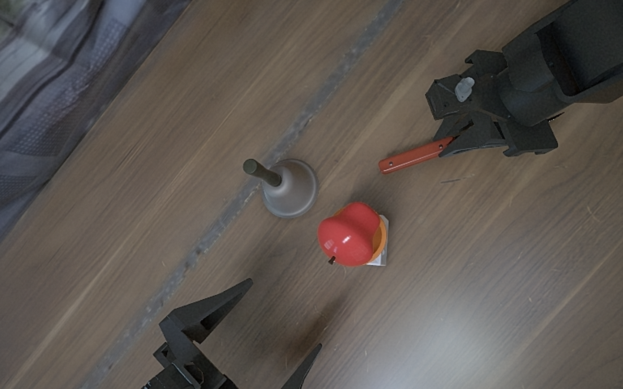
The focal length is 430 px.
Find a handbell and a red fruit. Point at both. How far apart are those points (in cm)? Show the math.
Handbell: pixel (289, 198), depth ≈ 50.6 cm
Red fruit: pixel (350, 229), depth ≈ 37.9 cm
Offset in the image plane ≈ 6.6 cm
Depth offset = 50.6 - 37.9 = 12.7 cm
Distance = √(offset in the image plane² + depth offset²) = √(6.6² + 12.7²) = 14.3 cm
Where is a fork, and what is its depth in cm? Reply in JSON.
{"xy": [423, 151], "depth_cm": 46.8}
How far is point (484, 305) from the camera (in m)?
0.461
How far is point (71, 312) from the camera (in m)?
0.607
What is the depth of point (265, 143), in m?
0.566
